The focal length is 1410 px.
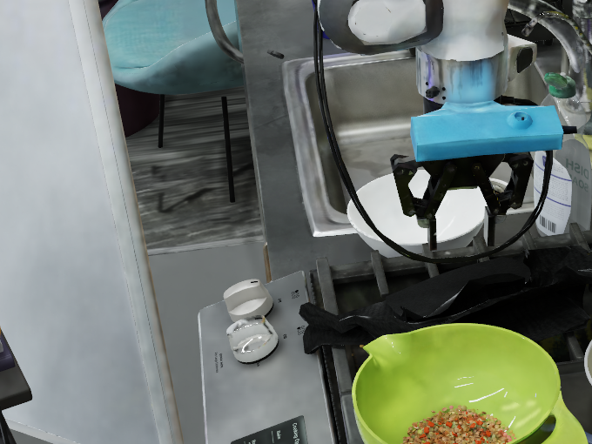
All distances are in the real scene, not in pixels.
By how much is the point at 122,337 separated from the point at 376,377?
2.997ft

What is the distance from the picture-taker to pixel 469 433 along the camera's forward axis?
51.71 inches

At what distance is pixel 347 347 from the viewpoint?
155.5 cm

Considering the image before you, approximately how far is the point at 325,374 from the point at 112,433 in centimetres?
86.1

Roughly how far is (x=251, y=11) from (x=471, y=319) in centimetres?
115.7

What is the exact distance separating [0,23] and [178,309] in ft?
4.575

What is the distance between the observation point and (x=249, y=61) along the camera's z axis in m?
2.316

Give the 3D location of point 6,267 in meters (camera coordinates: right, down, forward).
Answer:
(-0.457, 0.072, 2.237)

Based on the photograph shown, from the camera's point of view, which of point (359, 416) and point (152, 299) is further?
point (152, 299)

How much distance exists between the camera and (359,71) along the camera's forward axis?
7.470 ft

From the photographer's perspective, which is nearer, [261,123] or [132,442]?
[261,123]

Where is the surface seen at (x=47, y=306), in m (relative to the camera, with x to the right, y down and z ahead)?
(-0.392, 0.134, 2.233)

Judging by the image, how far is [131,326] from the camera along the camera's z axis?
84.45 inches

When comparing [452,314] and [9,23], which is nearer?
[452,314]

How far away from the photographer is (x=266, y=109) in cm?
216.3

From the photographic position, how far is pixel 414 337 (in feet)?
4.387

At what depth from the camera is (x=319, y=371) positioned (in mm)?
1464
